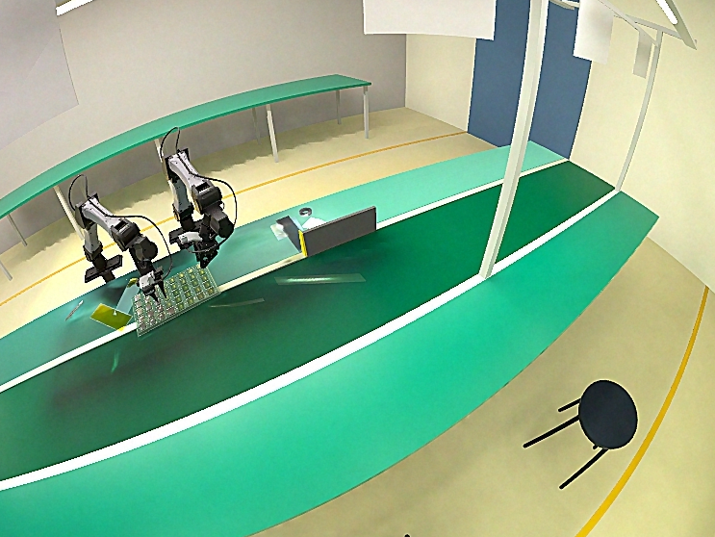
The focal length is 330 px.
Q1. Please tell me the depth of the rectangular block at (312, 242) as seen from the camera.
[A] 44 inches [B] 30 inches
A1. A

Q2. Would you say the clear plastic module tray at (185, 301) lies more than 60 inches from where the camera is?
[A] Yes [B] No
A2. B

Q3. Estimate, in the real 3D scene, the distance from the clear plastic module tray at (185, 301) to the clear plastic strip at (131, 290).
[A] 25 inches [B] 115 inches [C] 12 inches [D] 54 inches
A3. C

